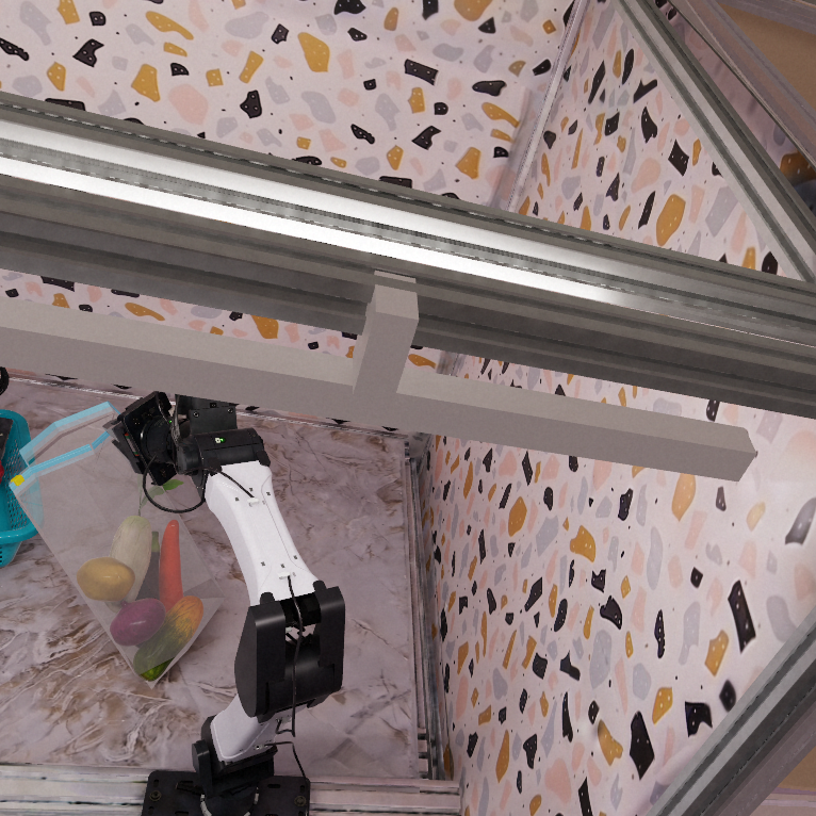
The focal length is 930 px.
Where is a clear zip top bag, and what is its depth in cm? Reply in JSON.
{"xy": [102, 575], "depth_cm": 117.4}
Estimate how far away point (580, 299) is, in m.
0.49
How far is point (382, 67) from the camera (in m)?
1.40
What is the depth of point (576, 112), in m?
1.34
